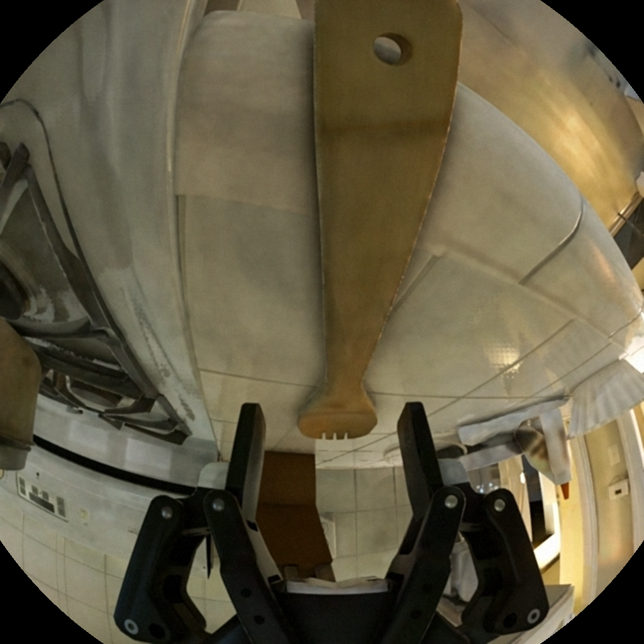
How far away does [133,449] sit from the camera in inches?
14.21

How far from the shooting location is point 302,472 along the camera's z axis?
345 mm

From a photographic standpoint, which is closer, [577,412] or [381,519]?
[577,412]

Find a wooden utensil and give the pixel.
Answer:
(357, 156)

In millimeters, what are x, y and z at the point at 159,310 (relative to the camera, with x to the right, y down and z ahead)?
(-68, -5, 97)

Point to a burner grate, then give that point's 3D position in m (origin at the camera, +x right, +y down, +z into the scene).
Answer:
[141, 382], at (-0.138, 0.046, 0.169)

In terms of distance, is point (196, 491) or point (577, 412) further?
point (577, 412)

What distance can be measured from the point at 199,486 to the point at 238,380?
7.9 centimetres

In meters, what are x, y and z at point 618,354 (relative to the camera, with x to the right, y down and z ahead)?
(0.314, 0.034, 0.156)

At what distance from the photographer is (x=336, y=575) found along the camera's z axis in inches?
15.75

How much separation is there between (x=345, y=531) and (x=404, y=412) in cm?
56.9

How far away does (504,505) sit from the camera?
0.061 meters

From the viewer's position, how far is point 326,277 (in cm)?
7.5

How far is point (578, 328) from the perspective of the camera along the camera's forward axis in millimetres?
113

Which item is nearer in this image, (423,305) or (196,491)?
(196,491)

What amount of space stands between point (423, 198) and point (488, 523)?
0.330 ft

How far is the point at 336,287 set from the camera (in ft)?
0.256

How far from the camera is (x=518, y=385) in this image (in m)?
0.180

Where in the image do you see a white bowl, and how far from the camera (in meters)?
[610, 385], 0.161 meters

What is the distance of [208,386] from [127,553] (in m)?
0.445
